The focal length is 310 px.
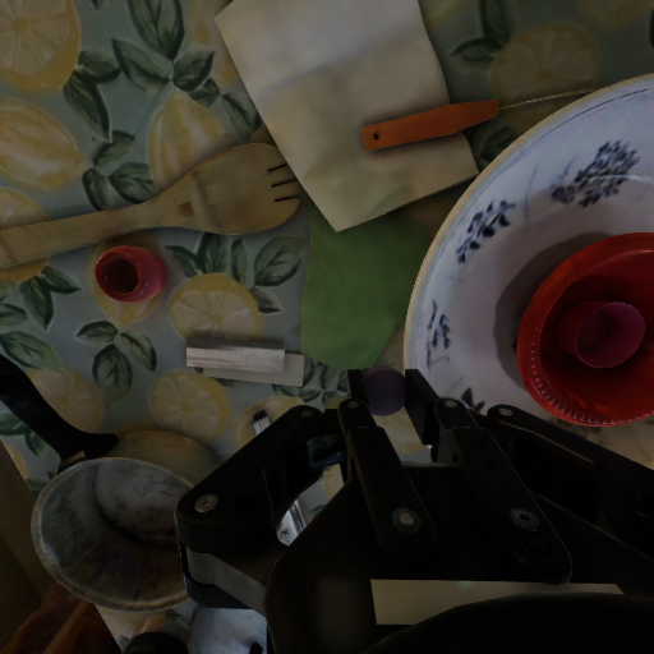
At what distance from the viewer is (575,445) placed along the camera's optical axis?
9.6 centimetres

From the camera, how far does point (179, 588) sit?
11.61 inches

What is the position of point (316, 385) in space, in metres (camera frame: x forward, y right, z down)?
(0.297, -0.010, 0.056)

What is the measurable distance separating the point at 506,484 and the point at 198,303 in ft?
0.864

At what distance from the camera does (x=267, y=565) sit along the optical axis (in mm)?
69

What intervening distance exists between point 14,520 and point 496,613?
1769mm

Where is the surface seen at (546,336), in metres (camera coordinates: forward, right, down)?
(0.276, 0.197, 0.009)

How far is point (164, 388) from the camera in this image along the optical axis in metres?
0.296

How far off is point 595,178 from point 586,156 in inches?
1.02

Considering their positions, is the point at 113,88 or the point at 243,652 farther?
the point at 243,652

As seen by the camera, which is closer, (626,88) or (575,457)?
(575,457)

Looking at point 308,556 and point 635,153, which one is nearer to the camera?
point 308,556

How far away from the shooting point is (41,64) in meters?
0.229

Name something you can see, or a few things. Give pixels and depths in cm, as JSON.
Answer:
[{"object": "flat rectangular card", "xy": [293, 362], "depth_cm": 28.8}, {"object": "white paper", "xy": [299, 92], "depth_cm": 23.5}, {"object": "wooden spatula", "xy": [238, 198], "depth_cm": 25.0}, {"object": "orange handled utensil", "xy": [422, 127], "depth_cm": 23.4}]

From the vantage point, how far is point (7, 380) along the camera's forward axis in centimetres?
23.5

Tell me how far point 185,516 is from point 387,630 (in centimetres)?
4.8

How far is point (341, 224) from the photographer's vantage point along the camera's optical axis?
9.43 inches

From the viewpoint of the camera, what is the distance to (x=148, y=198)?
0.830 feet
